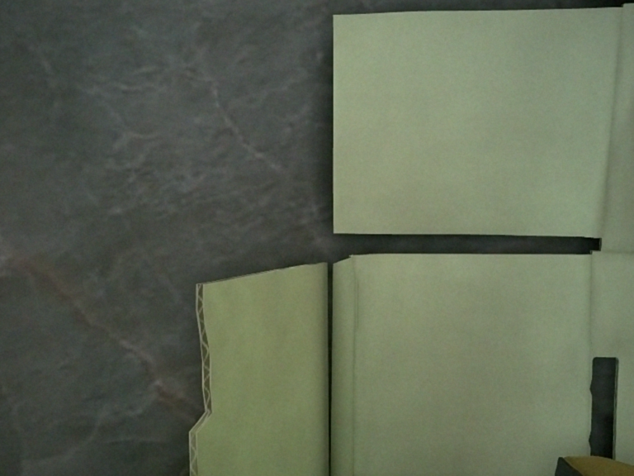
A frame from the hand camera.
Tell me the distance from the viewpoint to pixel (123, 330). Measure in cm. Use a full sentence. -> The camera sees pixel (123, 330) at a depth of 11 centimeters.
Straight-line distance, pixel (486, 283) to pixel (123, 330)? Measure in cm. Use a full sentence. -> Measured point to point, pixel (486, 283) and pixel (123, 330) are 6 centimeters apart.
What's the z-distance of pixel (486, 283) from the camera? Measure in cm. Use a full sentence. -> From the viewpoint of this photo, pixel (486, 283) is 10 centimeters away.
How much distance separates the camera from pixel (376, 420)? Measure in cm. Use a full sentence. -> Along the camera's viewing axis, pixel (376, 420) is 11 centimeters out.
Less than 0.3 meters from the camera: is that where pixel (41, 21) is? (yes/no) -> yes
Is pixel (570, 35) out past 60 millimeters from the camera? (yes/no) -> yes
